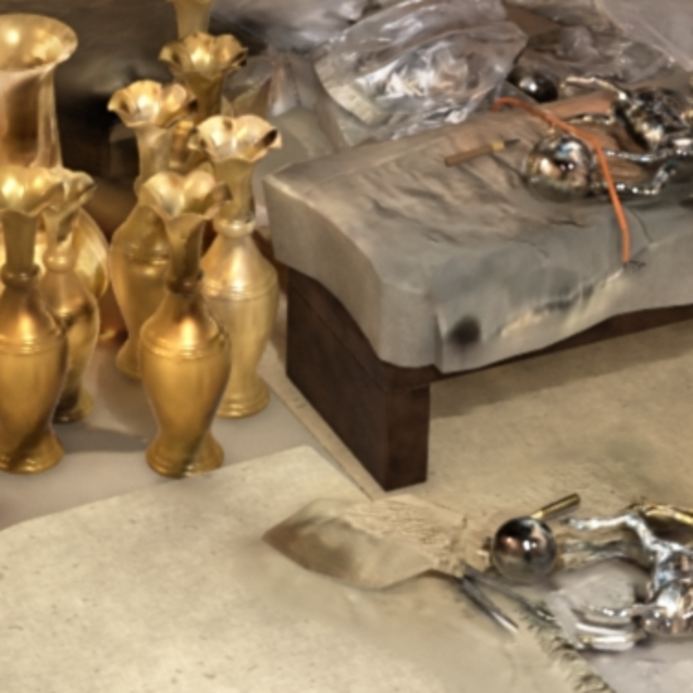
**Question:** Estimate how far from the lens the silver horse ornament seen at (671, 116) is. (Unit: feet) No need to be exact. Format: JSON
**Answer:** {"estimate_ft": 15}

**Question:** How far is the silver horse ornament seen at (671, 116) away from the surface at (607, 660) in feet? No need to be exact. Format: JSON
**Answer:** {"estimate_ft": 2}

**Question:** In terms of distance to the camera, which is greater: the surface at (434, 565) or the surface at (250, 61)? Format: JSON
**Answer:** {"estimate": "surface at (250, 61)"}

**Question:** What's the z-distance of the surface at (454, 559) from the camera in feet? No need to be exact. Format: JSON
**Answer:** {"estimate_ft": 14}

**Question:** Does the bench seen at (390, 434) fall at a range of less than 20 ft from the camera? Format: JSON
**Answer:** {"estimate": true}

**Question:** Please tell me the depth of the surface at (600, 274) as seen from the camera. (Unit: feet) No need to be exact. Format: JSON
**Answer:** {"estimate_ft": 15}

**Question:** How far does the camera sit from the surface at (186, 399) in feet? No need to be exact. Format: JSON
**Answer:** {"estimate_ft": 15}

